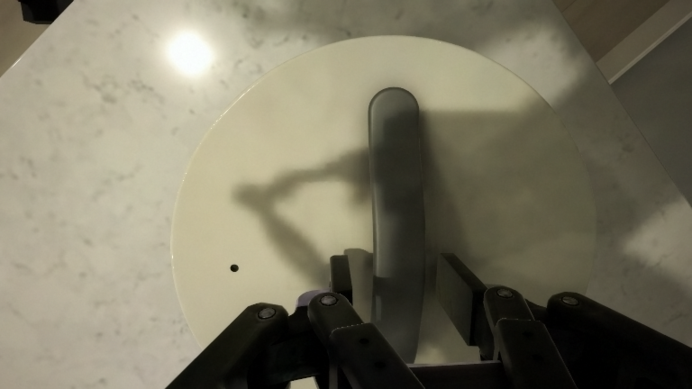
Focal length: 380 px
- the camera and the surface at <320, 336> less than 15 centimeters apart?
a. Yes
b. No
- a
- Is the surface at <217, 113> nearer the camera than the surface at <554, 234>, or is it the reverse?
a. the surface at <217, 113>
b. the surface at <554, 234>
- b
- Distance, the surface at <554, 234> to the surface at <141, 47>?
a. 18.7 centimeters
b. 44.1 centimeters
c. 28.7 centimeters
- c
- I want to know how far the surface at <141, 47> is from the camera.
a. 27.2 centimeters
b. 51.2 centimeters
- a
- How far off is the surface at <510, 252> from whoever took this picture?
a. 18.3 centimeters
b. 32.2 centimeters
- a
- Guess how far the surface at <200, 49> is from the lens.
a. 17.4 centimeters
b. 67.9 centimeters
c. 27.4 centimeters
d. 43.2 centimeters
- c
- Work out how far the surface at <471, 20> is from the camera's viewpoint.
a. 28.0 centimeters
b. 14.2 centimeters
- a
